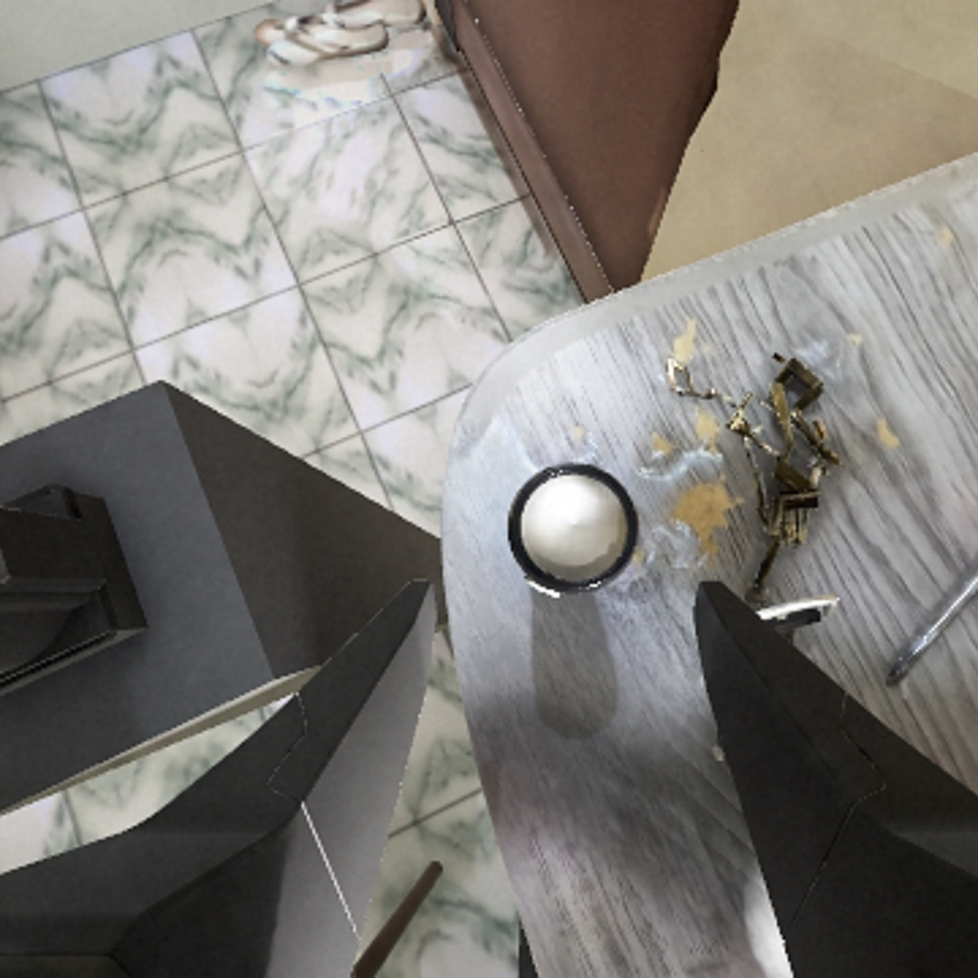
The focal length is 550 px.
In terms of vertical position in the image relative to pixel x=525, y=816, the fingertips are further up.
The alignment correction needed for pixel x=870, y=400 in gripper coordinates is 5.5in to the right and 0.6in down.
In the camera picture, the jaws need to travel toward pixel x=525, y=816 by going down.
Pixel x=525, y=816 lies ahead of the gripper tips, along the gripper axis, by 1.2in.
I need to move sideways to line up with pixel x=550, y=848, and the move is 0.1in to the left.
